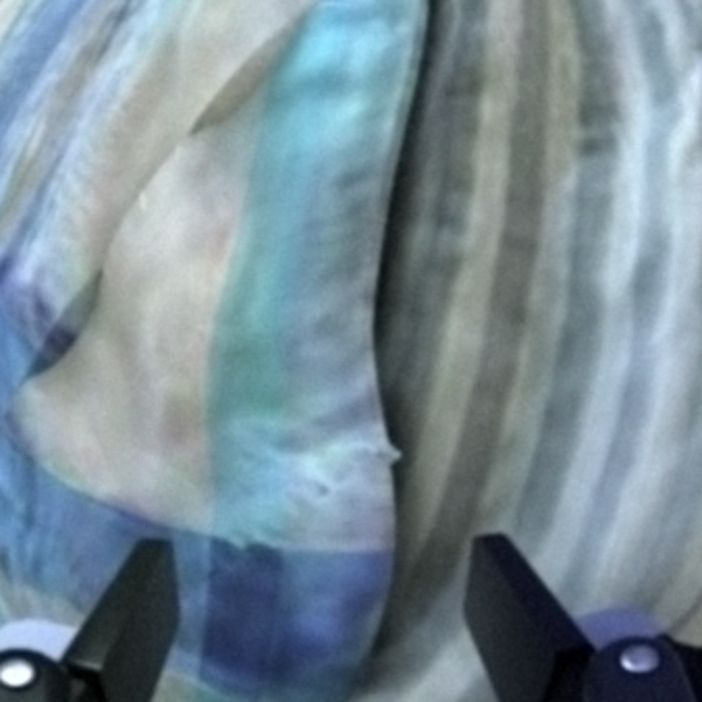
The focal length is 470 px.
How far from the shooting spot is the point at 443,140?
122 millimetres

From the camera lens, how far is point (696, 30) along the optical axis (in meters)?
0.083

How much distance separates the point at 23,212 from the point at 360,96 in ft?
0.511

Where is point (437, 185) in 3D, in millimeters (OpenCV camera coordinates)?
(24, -44, 122)

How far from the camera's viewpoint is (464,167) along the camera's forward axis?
4.69 inches

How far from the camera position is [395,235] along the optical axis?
126 millimetres

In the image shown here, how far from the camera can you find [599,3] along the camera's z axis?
0.106 m

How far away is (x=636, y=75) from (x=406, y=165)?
0.248 feet

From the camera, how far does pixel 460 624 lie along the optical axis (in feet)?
0.332

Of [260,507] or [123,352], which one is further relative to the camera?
[123,352]

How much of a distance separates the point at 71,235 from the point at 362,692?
0.542 ft

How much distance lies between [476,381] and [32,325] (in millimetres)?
148

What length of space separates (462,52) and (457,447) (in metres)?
0.115

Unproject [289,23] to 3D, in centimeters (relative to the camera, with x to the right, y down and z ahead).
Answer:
(-1.8, -10.2, 12.1)

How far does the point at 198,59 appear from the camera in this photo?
0.422 feet

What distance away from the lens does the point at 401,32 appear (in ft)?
0.358

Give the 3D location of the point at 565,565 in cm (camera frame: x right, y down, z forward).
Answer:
(5.0, 5.2, 9.5)

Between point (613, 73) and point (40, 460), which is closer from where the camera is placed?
point (613, 73)

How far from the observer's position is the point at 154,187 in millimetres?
126

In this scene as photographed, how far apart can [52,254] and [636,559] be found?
0.194 meters
